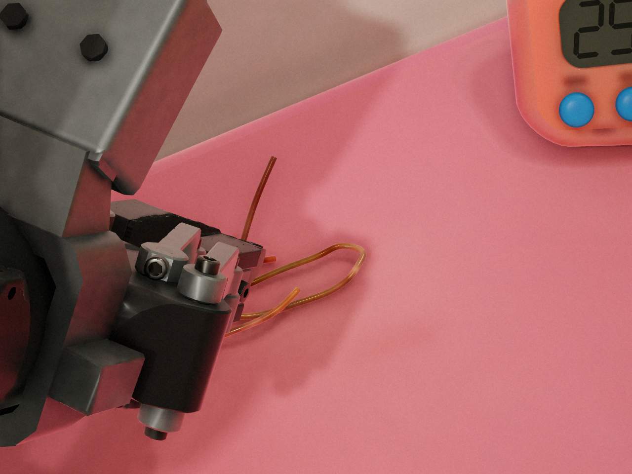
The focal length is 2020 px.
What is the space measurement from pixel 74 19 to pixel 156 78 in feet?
0.071

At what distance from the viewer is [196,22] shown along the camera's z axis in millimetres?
430

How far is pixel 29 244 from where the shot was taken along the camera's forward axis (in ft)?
1.349

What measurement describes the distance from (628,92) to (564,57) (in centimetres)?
2.2

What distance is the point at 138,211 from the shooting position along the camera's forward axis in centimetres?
52.1

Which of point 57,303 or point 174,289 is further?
point 174,289

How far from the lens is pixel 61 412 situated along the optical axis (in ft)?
1.383

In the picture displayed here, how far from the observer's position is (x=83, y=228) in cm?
41.7

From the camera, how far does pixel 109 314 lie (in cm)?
42.5

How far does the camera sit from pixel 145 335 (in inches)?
17.00

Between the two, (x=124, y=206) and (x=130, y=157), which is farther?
(x=124, y=206)

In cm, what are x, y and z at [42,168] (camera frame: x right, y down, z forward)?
(-5.6, -1.4, 41.5)

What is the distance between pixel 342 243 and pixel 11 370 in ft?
0.653

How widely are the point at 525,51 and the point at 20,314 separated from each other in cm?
24.4

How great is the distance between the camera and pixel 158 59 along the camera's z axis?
16.53 inches

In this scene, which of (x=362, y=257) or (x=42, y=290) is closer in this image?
(x=42, y=290)

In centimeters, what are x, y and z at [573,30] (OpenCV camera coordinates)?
(7.6, -6.1, 59.5)
